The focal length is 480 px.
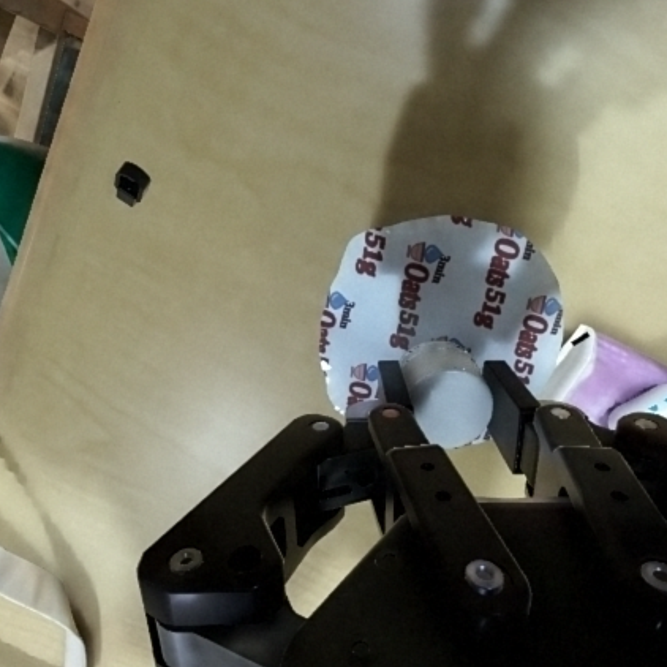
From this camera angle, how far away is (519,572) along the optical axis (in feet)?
0.227

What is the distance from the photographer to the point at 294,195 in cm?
25.1

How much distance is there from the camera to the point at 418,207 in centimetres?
25.2

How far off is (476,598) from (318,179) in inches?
8.60

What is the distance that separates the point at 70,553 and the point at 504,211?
363mm

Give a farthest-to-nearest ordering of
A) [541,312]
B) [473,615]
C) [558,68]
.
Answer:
1. [558,68]
2. [541,312]
3. [473,615]

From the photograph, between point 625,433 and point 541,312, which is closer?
point 625,433

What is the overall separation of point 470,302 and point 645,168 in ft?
0.460

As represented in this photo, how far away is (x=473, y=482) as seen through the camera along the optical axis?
0.307m

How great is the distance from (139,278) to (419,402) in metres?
0.186

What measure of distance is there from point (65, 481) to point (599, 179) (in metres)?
0.367

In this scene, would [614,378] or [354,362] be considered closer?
[354,362]

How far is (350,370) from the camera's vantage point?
0.634ft

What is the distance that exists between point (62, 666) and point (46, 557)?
0.362ft

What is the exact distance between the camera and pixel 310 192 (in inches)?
9.87

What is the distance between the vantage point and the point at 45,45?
0.536 metres

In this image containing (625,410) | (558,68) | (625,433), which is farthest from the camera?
(625,410)

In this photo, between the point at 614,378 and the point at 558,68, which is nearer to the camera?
the point at 558,68

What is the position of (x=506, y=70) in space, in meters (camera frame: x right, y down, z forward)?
(0.083, -0.126, 0.229)

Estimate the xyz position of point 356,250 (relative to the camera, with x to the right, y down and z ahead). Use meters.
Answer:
(0.009, -0.030, 0.177)

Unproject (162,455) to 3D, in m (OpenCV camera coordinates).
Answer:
(-0.110, 0.079, 0.307)

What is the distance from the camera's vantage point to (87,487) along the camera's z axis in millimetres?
317

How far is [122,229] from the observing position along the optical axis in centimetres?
26.0
